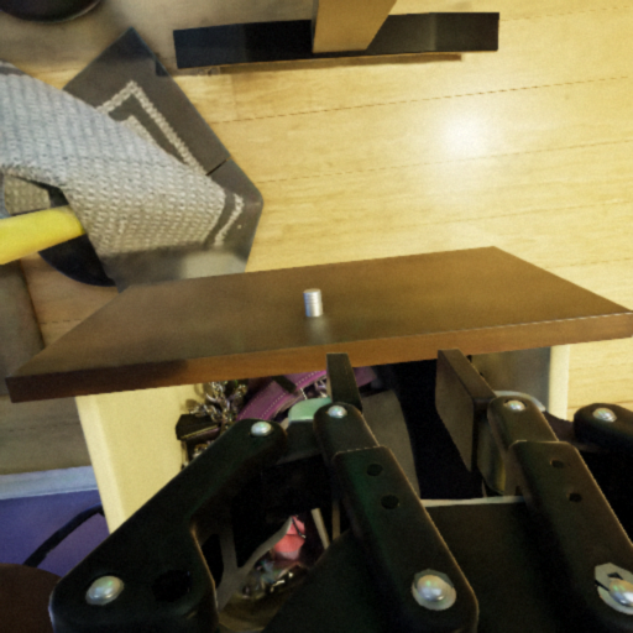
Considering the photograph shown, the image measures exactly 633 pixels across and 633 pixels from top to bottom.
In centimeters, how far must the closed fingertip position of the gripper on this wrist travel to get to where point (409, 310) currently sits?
16.4

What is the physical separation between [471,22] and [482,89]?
19.0 cm

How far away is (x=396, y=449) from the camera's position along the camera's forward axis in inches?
17.26

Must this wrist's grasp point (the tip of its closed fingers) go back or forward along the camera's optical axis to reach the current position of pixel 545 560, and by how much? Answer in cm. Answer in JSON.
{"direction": "back", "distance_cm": 8.8}

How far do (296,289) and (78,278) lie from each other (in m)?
0.969

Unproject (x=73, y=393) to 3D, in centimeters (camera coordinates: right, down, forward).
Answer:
(-13.6, 4.3, 29.4)

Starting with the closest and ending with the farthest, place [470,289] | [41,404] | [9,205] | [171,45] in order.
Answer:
[470,289], [9,205], [171,45], [41,404]

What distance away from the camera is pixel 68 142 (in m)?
0.944

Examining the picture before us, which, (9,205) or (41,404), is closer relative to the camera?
(9,205)

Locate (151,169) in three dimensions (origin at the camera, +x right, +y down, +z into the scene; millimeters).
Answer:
(-321, -285, 1022)

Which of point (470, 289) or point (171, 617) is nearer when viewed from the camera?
point (171, 617)

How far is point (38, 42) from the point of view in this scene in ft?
3.612

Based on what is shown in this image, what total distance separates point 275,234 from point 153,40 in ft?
1.561

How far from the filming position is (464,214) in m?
1.231

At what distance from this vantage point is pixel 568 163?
3.948ft

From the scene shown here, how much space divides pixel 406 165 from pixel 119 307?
0.918 m

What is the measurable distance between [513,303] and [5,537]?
1.295 metres

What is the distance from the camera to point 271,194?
1.205 meters

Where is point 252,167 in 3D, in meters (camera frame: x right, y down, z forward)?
(-0.144, -0.336, 1.186)

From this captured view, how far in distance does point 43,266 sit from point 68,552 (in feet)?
2.100

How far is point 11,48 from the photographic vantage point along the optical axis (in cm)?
110.3

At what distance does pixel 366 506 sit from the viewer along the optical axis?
8.6 centimetres

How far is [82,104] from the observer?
103.6 cm

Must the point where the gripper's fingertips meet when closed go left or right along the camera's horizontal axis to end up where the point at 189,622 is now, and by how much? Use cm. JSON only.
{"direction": "left", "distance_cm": 4.3}

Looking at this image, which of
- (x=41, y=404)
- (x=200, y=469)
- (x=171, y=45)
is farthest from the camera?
(x=41, y=404)

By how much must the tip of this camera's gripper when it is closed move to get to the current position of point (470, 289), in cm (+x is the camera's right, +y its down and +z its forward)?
(8.1, -3.9, 19.0)

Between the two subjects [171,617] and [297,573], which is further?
[297,573]
